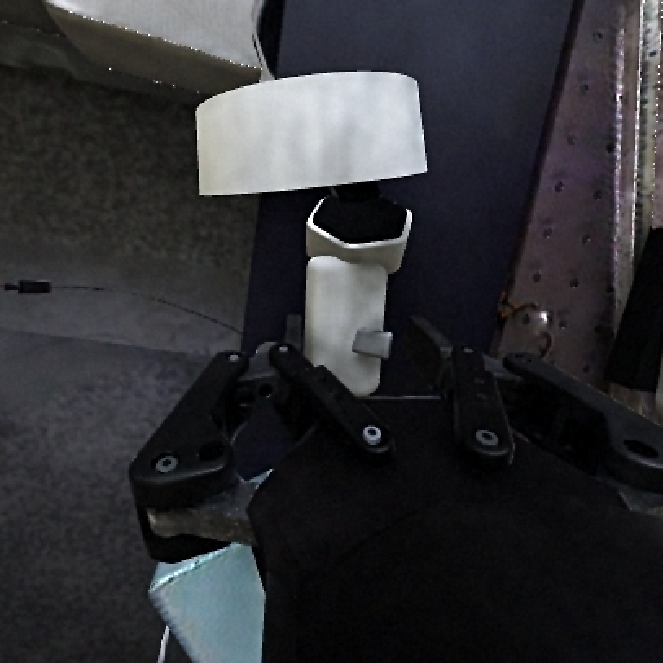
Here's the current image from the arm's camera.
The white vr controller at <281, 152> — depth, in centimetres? 8.4
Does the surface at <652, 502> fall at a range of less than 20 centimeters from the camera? Yes.
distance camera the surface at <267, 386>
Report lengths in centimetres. 11.7
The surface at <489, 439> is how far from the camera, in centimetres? 8.1
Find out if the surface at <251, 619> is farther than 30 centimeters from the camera No.
